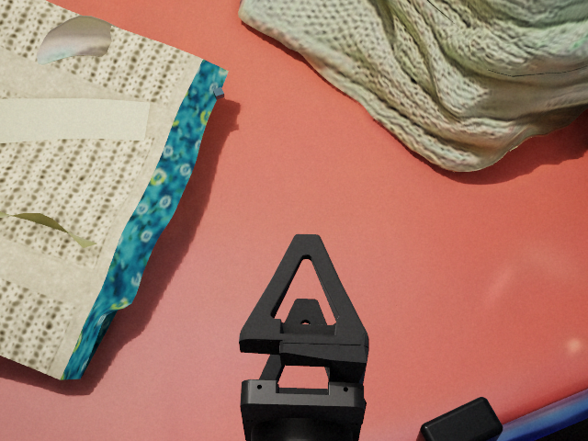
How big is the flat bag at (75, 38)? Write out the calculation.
Real size ≈ 6.9 cm
Opposite edges: (42, 43), (110, 33)
Size in pixels = sqrt((110 - 42)^2 + (43 - 33)^2) = 69 px
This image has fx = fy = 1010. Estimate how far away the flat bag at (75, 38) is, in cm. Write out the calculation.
Depth = focal length * real size / size in pixels = 1010 * 6.9 / 69 = 101.0 cm
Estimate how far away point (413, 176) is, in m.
1.045
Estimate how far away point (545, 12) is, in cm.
92.3
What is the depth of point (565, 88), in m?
0.999
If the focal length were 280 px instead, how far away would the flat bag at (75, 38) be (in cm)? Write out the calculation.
Depth = focal length * real size / size in pixels = 280 * 6.9 / 69 = 28.0 cm
